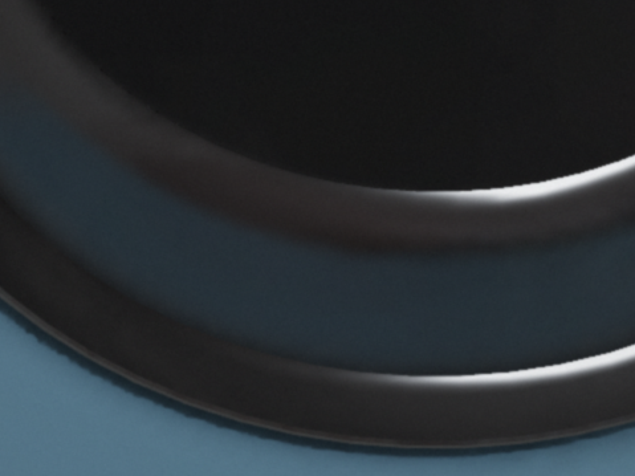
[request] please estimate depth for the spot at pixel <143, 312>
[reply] I'd estimate 0.41m.
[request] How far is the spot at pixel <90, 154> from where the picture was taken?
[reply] Maybe 0.41m.
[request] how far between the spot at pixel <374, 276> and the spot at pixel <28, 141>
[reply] Close to 0.04m.
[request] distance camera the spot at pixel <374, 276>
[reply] I'd say 0.40m.
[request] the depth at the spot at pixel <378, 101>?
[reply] It's about 0.41m away.
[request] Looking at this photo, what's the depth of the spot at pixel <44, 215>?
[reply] Maybe 0.42m.
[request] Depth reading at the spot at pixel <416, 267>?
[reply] Depth: 0.40m.
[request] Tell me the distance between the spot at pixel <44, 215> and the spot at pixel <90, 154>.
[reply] Approximately 0.01m.
